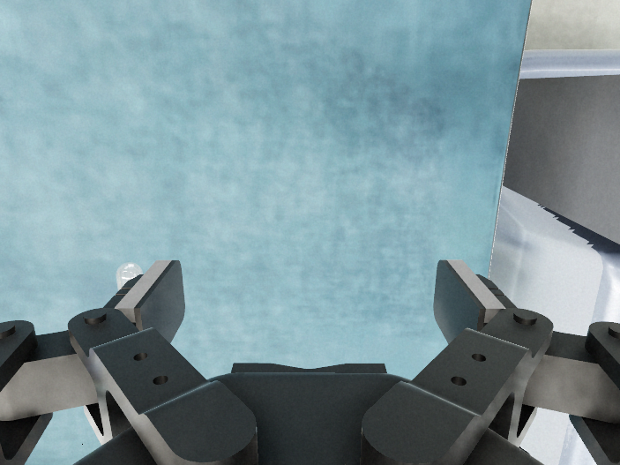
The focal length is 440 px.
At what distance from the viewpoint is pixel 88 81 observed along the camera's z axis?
314mm

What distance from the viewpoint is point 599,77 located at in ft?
1.396

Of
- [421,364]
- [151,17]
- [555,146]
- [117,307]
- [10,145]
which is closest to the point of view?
[117,307]

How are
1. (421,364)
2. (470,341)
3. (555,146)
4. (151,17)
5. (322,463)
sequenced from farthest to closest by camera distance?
(555,146), (421,364), (151,17), (470,341), (322,463)

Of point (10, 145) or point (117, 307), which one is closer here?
point (117, 307)

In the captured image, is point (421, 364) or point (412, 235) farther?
point (421, 364)

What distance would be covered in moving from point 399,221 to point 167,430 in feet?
0.992

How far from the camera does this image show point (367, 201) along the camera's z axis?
34.2 cm

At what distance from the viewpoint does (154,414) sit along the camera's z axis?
63mm

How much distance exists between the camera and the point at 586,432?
99 mm

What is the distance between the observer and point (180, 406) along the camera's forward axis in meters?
0.064

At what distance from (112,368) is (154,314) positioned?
0.046m

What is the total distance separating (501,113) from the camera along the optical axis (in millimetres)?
322

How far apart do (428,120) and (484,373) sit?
0.274 meters

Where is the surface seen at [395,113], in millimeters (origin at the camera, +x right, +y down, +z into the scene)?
(61, -85, 322)

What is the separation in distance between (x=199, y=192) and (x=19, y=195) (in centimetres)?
13.9

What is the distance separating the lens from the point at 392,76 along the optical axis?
31.4 cm

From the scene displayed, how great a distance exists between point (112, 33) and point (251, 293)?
0.706ft

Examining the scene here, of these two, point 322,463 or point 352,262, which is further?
point 352,262

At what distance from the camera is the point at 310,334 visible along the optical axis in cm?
37.7

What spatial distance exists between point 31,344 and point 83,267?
0.941 feet

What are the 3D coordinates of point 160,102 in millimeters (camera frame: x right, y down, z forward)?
(-108, -93, 319)

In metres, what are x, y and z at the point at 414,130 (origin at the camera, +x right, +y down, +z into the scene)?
(0.076, -0.074, 0.325)
